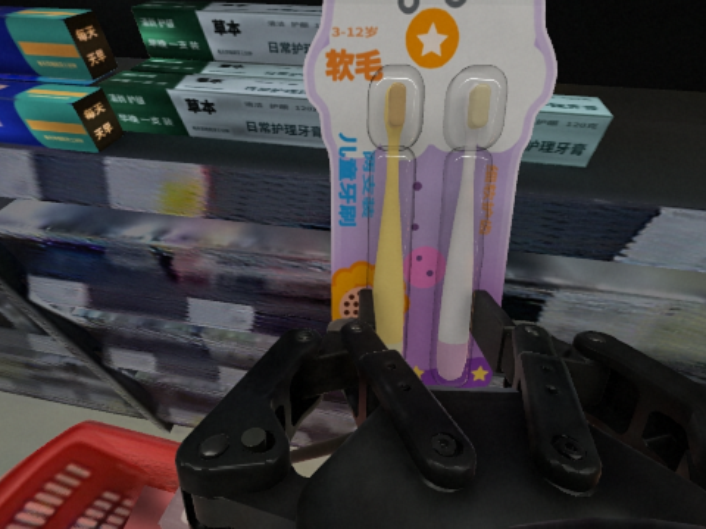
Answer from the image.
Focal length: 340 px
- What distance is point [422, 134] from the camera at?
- I'd estimate 6.0 inches.
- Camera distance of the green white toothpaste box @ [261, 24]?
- Approximately 13.4 inches.
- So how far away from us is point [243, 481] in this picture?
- Point [243, 481] sits about 2.8 inches away.
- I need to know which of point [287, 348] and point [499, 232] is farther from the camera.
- Looks like point [499, 232].
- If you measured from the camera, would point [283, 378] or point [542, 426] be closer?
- Point [542, 426], it seems.
